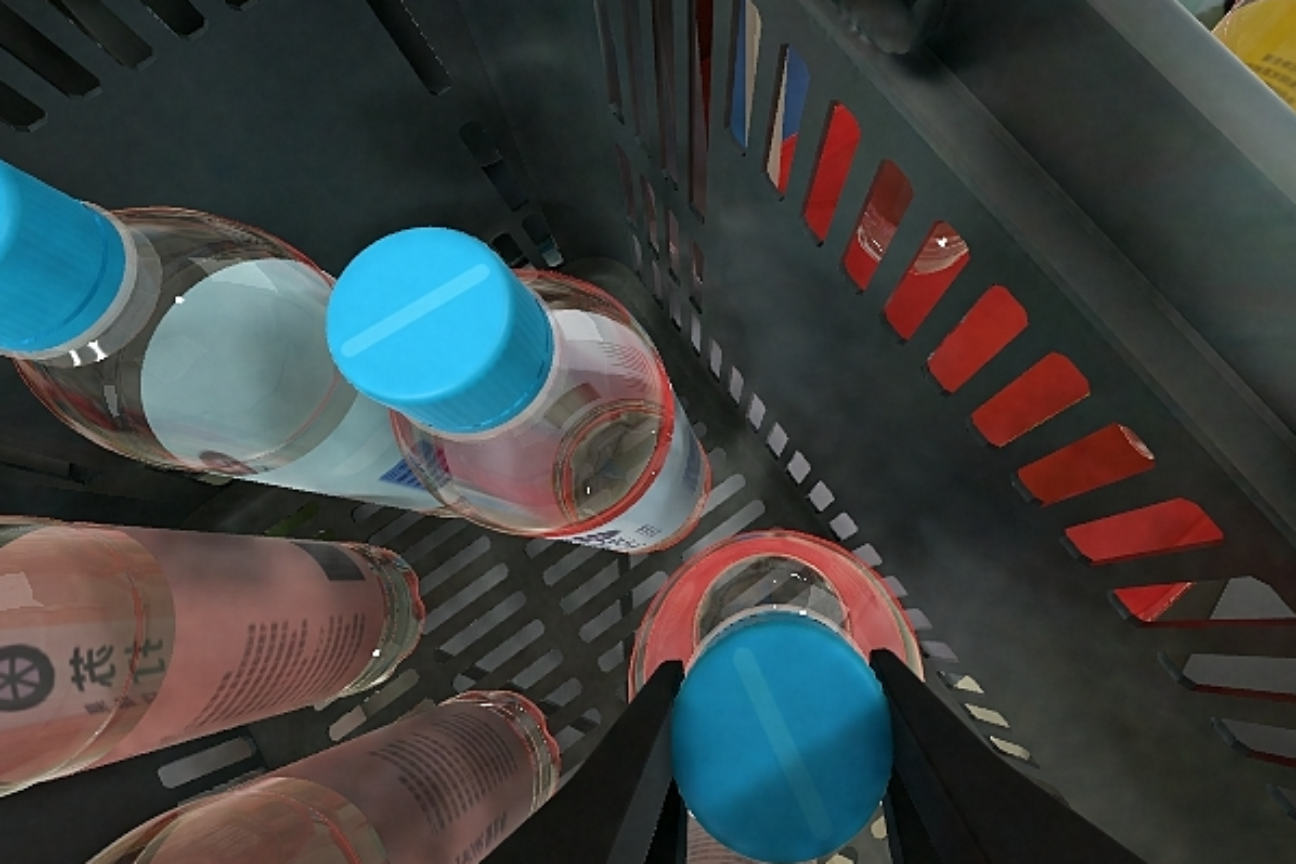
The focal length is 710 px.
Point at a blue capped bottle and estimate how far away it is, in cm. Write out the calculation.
Location: (612, 436)
Edge pixels: (486, 528), (652, 344)
Span in the image = sqrt((652 - 486)^2 + (528 - 344)^2) = 248 px
Physical span: about 5.2 cm
Depth = focal length * physical span / span in the image = 710 * 5.2 / 248 = 14.9 cm
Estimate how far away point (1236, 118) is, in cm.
7.6
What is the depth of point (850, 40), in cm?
10.9
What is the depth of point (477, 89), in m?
0.23
